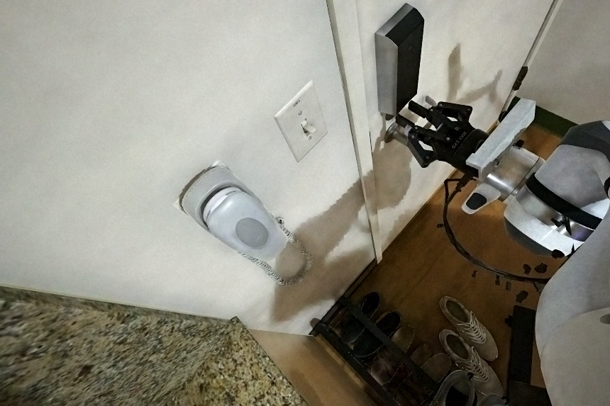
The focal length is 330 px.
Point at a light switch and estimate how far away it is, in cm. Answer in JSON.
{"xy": [288, 122], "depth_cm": 42.8}
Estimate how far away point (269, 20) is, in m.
0.320
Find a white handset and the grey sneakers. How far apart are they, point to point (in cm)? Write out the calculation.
White handset: at (240, 226), depth ≈ 33.6 cm
Grey sneakers: at (456, 395), depth ≈ 95.2 cm
Gap across the image ≈ 74.5 cm
Depth gap = 95.2 - 33.6 = 61.6 cm
Distance = √(gap across the image² + depth gap²) = √(74.5² + 61.6²) = 96.7 cm
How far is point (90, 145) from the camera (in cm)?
26.6
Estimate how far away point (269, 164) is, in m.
0.460
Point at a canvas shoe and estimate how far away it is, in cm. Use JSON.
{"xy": [483, 341], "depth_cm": 125.0}
